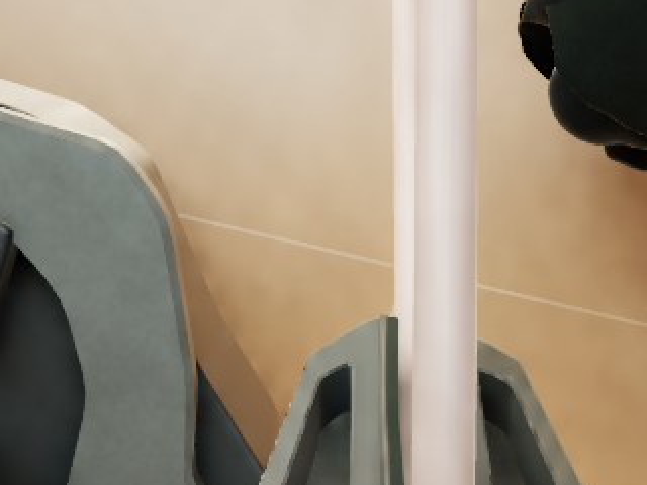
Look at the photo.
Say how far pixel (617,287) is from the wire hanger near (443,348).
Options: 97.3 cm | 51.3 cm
97.3 cm
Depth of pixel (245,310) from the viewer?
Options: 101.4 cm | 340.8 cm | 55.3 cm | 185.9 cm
101.4 cm
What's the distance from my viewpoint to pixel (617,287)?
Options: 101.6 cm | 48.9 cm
101.6 cm
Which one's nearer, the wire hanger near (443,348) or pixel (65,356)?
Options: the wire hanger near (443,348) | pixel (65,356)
the wire hanger near (443,348)
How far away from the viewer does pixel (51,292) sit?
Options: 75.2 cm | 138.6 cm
75.2 cm
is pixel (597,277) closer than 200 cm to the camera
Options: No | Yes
Yes
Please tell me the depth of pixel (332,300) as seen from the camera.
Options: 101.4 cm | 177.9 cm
101.4 cm
